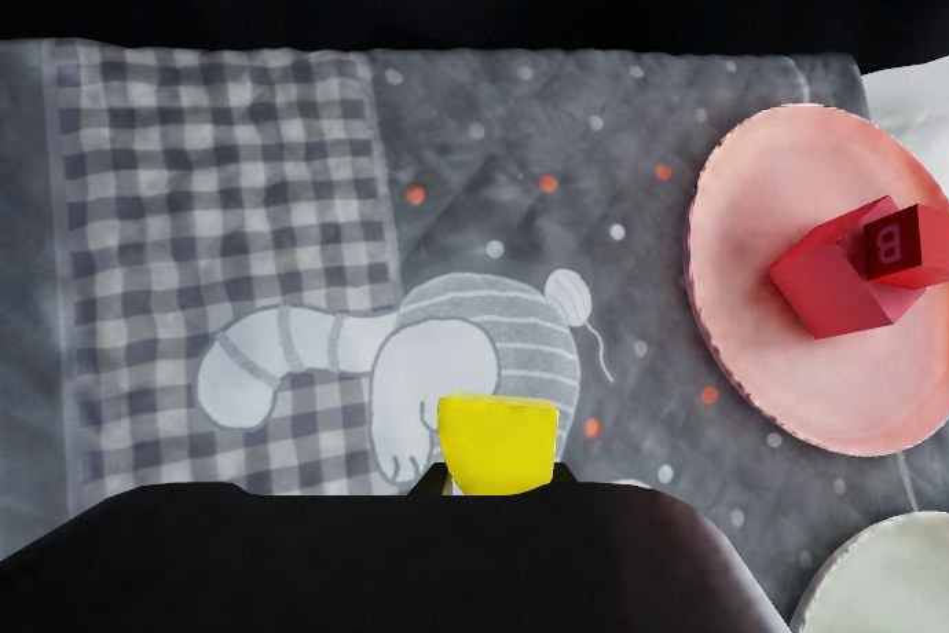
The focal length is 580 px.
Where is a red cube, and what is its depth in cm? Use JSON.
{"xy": [814, 262], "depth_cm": 29.9}
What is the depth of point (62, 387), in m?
0.225
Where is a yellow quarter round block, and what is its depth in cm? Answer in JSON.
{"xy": [476, 431], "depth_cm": 13.5}
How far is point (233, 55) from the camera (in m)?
0.269
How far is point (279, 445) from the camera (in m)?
0.240
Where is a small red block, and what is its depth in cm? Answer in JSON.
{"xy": [902, 251], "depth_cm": 26.6}
